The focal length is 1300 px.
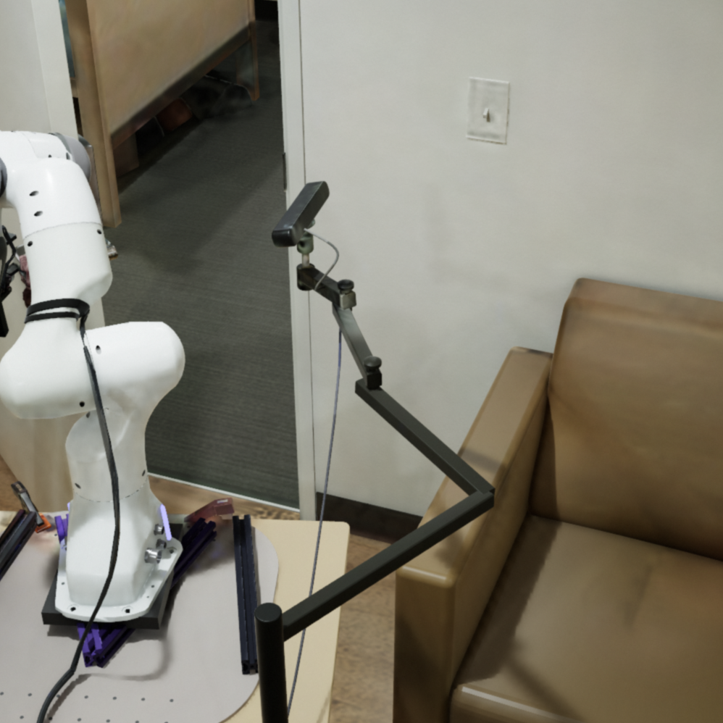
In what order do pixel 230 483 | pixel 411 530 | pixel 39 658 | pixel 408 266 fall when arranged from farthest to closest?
pixel 230 483
pixel 411 530
pixel 408 266
pixel 39 658

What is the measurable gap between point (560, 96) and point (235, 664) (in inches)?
47.32

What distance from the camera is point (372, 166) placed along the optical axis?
103.05 inches

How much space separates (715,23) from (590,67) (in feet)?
0.760

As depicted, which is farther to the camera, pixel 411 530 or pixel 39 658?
pixel 411 530

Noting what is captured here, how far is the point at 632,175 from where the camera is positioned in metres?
2.431

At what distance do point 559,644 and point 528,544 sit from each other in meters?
0.278

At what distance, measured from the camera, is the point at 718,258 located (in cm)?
245.9

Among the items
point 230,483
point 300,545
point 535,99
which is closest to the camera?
point 300,545

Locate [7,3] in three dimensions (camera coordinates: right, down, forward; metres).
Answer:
(-0.581, -0.587, 2.134)

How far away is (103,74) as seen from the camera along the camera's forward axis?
4.216 metres

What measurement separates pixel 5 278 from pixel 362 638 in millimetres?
1160

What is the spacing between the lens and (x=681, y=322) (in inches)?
96.05

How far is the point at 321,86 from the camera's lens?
8.398 ft

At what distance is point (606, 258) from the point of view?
254.3 cm

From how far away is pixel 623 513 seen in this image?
2492 millimetres

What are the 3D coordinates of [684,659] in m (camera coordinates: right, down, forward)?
(0.557, 0.513, 2.235)

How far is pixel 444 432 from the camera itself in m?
2.923

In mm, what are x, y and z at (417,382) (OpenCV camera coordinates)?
(124, 47, 2873)

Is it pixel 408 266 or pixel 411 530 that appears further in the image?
pixel 411 530

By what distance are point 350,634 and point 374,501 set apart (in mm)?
346

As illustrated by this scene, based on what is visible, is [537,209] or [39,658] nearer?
[39,658]

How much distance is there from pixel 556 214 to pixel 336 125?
1.545ft
